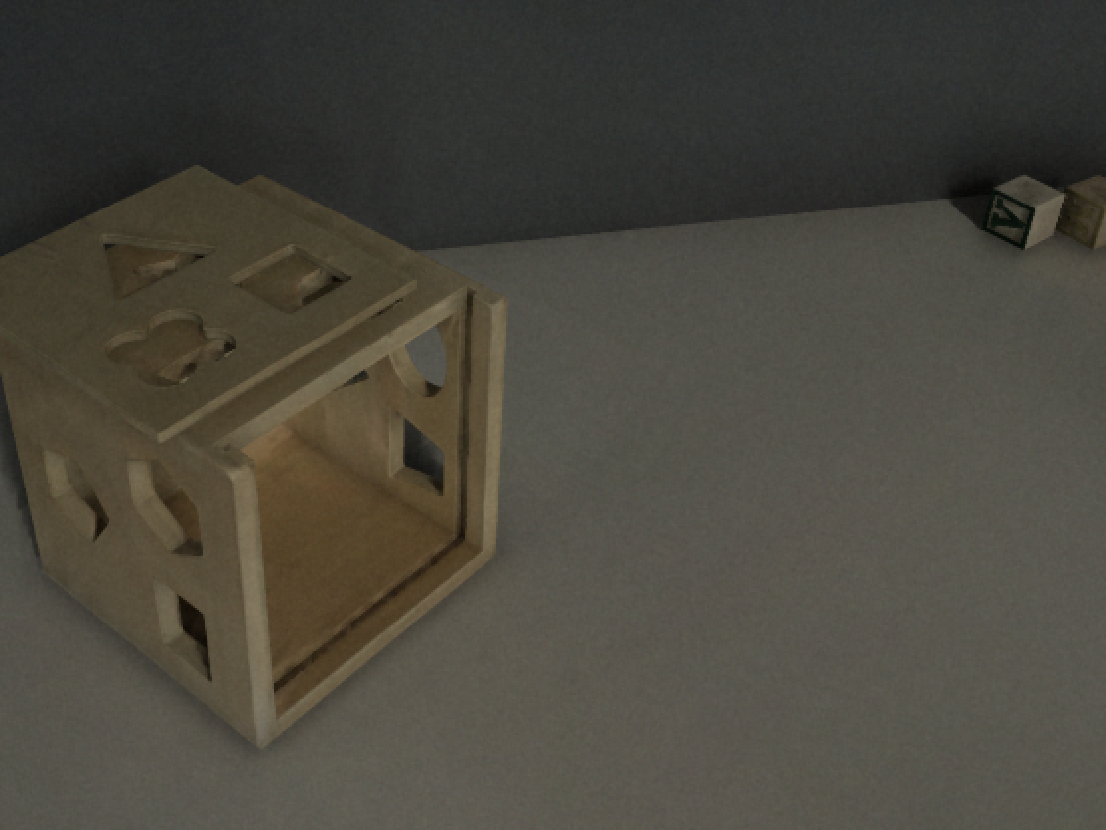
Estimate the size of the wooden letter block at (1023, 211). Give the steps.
Physical size ≈ 4.6 cm
Endpoints: (990, 195), (1056, 228)
Size in the image = √((1056 − 990)² + (228 − 195)²) = 74 px
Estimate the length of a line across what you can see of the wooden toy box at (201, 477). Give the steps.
Physical size ≈ 21.2 cm
Endpoints: (65, 591), (451, 270)
Size in the image = √((451 − 65)² + (591 − 270)²) = 502 px
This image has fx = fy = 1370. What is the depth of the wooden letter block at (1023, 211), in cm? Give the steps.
Distance = focal length × physical size ÷ size in the image = 1370 × 4.6 ÷ 74 = 85.2 cm
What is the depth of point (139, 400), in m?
0.469
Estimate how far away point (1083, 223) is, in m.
0.819
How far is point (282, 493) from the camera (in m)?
0.628
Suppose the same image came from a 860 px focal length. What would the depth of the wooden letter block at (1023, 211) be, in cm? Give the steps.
Distance = focal length × physical size ÷ size in the image = 860 × 4.6 ÷ 74 = 53.5 cm
